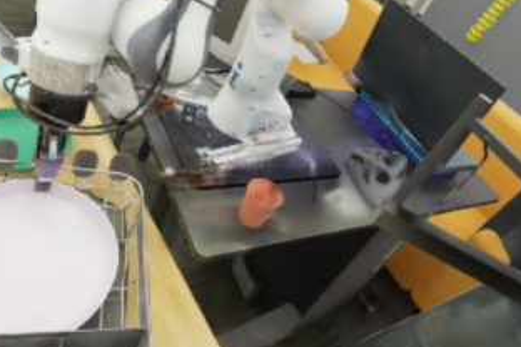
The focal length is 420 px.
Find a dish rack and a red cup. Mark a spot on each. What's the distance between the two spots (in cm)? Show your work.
Dish rack: at (87, 167), depth ≈ 73.8 cm
Red cup: at (269, 194), depth ≈ 89.3 cm
Gap in the image plane ≈ 32.5 cm
Depth gap = 89.3 - 73.8 = 15.5 cm
Total distance = sqrt(gap in the image plane^2 + depth gap^2) = sqrt(32.5^2 + 15.5^2) = 36.0 cm
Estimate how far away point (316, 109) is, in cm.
140.8
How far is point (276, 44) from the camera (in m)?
0.85
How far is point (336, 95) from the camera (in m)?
1.56
